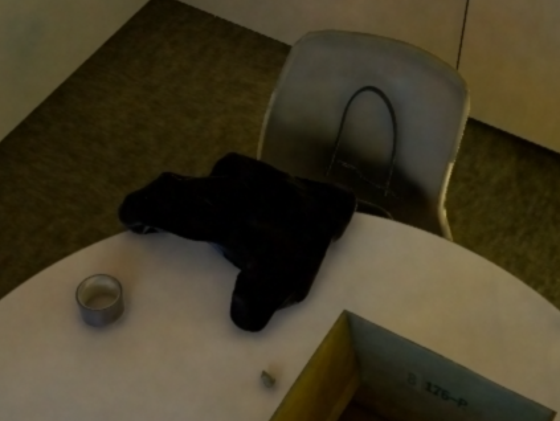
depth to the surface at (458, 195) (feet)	10.4
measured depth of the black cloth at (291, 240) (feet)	6.5
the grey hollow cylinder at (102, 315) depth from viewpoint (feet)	6.4
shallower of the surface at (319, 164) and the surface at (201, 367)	surface at (201, 367)
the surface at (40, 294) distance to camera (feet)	6.6
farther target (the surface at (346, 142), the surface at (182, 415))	surface at (346, 142)
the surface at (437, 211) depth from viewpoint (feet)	7.4
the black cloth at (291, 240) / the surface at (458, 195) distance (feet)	4.3
